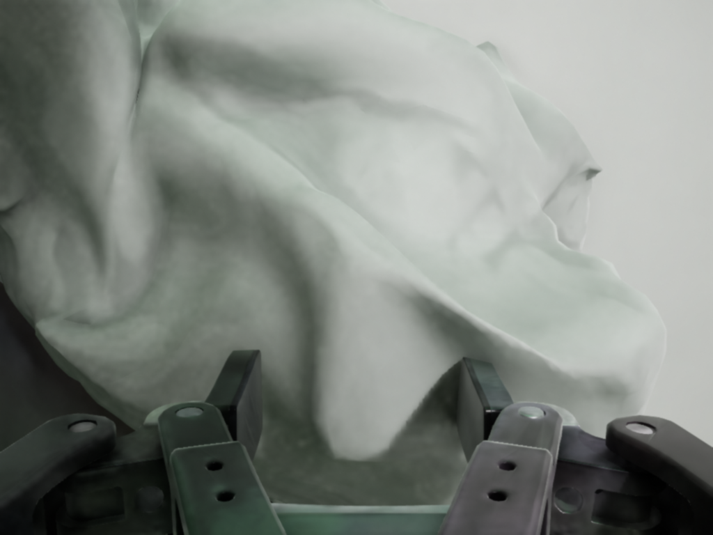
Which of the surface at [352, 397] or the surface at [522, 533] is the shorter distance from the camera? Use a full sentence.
The surface at [352, 397] and the surface at [522, 533] differ in depth, and the closer of them is the surface at [522, 533].

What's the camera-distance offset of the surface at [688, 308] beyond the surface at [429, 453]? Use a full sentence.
The distance from the camera to the surface at [688, 308] exceeds that to the surface at [429, 453] by 23.5 cm.

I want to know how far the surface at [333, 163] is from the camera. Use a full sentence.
The surface at [333, 163] lies at roughly 22.5 cm from the camera.

